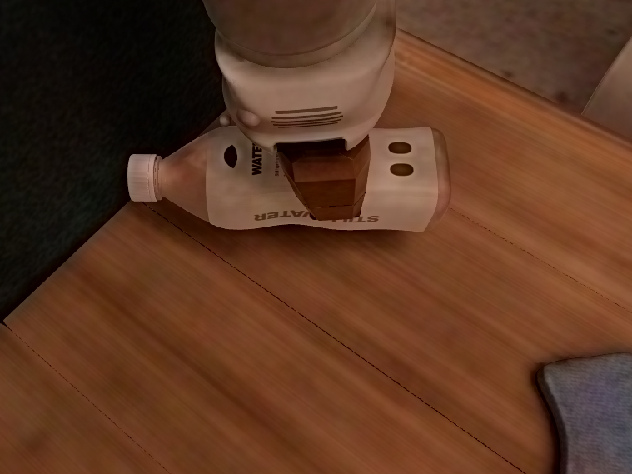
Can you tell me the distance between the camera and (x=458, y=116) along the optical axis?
0.60 metres

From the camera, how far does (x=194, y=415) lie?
18.52 inches

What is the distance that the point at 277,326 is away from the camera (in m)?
0.50

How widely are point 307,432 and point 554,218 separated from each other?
25.9 cm

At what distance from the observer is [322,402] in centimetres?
47.1

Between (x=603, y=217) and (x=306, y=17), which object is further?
(x=603, y=217)

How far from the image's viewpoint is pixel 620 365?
456mm

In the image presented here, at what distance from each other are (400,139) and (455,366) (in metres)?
0.17

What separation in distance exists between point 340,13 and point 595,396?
1.038 feet

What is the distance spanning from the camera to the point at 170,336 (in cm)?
50.3

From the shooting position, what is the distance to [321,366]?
48.5cm

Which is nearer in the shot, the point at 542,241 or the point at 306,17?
the point at 306,17

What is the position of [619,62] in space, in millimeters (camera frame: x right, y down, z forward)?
(381, -219, 872)

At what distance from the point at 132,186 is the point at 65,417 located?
0.18 meters

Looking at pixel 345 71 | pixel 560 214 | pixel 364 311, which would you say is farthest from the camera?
pixel 560 214

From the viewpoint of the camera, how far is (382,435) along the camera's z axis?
18.02 inches

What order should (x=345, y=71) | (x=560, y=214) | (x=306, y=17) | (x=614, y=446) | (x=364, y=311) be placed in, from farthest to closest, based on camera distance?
(x=560, y=214) → (x=364, y=311) → (x=614, y=446) → (x=345, y=71) → (x=306, y=17)

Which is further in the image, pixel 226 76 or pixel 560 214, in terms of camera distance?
pixel 560 214

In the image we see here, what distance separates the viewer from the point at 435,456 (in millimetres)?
449

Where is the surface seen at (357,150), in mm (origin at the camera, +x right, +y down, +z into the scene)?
(22, -46, 359)

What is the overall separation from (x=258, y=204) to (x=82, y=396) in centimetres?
20.3

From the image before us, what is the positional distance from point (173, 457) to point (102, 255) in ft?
0.60

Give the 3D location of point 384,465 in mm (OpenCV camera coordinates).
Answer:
(46, 155, 447)
